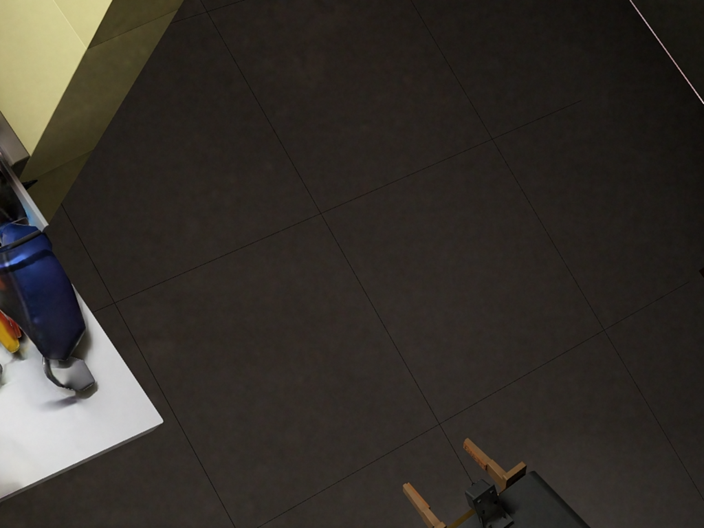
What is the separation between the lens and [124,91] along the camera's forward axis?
137.5cm

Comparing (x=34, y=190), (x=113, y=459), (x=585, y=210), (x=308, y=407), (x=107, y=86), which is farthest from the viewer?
(x=585, y=210)

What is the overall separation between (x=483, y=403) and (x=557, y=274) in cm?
32.9

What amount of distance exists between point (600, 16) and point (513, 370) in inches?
34.23

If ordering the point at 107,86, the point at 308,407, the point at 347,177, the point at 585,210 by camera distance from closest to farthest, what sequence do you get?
the point at 107,86
the point at 308,407
the point at 347,177
the point at 585,210

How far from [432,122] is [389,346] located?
48.0cm

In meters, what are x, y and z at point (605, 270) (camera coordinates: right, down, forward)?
(0.496, 0.013, 2.696)

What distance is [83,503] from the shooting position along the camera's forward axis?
210.3 cm

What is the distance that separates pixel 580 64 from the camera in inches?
112.82

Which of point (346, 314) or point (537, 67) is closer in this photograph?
point (346, 314)

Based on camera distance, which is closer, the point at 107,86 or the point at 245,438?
the point at 107,86

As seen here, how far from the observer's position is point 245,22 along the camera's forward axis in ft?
8.36

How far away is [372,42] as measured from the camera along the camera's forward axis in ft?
8.71

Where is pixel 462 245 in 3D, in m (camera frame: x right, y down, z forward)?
(0.206, -0.034, 2.573)

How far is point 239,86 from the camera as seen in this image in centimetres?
249.3

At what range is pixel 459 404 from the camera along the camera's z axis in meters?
2.45

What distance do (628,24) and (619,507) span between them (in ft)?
3.50

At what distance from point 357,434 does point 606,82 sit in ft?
3.29

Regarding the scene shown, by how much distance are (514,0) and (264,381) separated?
41.03 inches

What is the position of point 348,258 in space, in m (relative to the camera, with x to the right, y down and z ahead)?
(-0.006, -0.010, 2.460)

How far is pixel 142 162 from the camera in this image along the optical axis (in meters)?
2.35

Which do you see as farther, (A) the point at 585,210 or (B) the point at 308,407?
(A) the point at 585,210

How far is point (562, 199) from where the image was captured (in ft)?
8.91
